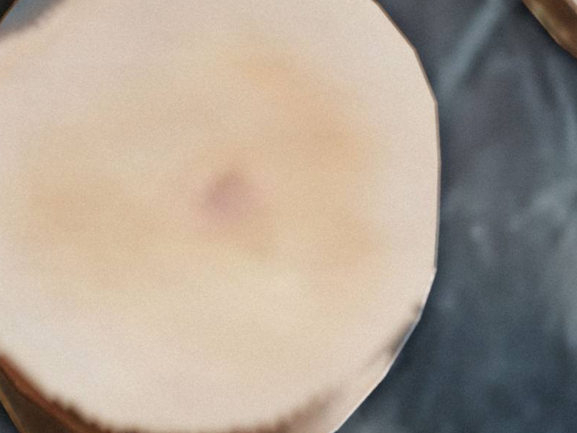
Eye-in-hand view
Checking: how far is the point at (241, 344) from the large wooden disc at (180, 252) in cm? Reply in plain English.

About 1.8 cm apart.

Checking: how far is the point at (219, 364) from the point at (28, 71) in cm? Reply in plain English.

About 5.5 cm apart.

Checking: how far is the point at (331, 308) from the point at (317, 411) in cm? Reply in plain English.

About 1.6 cm apart.

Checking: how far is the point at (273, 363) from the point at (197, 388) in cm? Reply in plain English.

About 1.3 cm apart.

